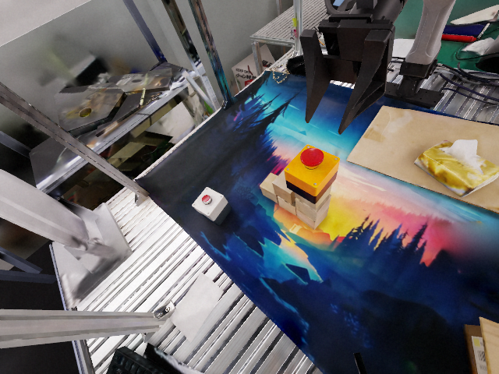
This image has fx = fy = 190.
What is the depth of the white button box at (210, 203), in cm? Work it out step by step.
Real span ≈ 10.6 cm
Endpoints: (199, 195), (226, 216)
Apparent span = √((226 - 199)² + (216 - 195)²) = 34 px
Depth = focal length · real span / apparent span = 190 · 10.6 / 34 = 59.2 cm
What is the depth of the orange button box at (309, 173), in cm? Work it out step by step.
Real span ≈ 9.6 cm
Endpoints: (295, 192), (327, 152)
Apparent span = √((327 - 295)² + (192 - 152)²) = 51 px
Depth = focal length · real span / apparent span = 190 · 9.6 / 51 = 35.8 cm
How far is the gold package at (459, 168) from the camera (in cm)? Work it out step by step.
Real span ≈ 14.6 cm
Endpoints: (438, 143), (477, 189)
Apparent span = √((477 - 438)² + (189 - 143)²) = 60 px
Depth = focal length · real span / apparent span = 190 · 14.6 / 60 = 46.2 cm
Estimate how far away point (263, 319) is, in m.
0.45
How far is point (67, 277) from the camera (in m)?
0.62
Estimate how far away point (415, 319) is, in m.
0.39
